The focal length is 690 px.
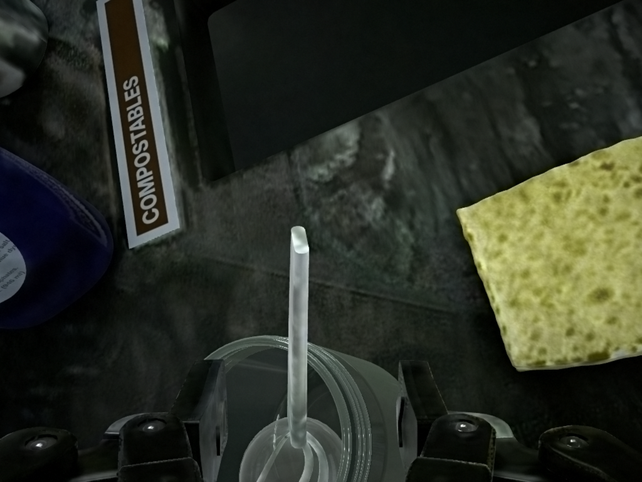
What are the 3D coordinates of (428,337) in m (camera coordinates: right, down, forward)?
(0.047, 0.042, 0.301)

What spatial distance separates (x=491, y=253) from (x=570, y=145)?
0.064 metres

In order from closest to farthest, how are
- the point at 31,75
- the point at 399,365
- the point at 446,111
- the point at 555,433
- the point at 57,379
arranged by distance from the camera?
the point at 555,433 → the point at 399,365 → the point at 446,111 → the point at 57,379 → the point at 31,75

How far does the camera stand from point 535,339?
263 mm

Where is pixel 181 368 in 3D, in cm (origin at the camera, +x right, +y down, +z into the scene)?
(-7.1, 6.5, 35.0)

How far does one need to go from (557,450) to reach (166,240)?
28.9 centimetres

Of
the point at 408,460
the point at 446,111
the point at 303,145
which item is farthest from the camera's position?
the point at 303,145

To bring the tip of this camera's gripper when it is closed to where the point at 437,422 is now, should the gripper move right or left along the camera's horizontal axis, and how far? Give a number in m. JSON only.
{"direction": "right", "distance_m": 0.024}

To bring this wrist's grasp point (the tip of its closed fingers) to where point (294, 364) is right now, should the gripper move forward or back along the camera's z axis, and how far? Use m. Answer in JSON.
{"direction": "forward", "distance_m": 0.044}

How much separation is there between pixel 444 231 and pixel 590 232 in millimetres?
67

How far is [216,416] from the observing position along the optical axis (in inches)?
6.07

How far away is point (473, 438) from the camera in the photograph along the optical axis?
0.398 feet

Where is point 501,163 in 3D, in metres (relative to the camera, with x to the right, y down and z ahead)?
(0.081, -0.035, 0.309)

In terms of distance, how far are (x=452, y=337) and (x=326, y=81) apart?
0.486 m

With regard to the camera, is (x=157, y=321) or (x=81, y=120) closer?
(x=157, y=321)

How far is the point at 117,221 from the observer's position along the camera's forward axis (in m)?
0.395

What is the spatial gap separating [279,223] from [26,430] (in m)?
0.230

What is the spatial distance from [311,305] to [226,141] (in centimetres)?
14.3

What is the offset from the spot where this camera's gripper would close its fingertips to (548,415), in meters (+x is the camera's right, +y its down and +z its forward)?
(0.092, 0.030, 0.098)

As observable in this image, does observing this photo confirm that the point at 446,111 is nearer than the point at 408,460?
No

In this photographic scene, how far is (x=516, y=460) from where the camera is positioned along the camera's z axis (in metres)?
0.126

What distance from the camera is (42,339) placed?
39.4 centimetres

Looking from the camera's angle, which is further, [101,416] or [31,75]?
[31,75]

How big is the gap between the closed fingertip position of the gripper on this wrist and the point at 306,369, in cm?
4.7

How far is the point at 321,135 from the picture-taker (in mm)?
353

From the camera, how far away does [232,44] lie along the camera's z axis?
0.654 meters

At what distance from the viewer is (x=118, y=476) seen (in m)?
0.101
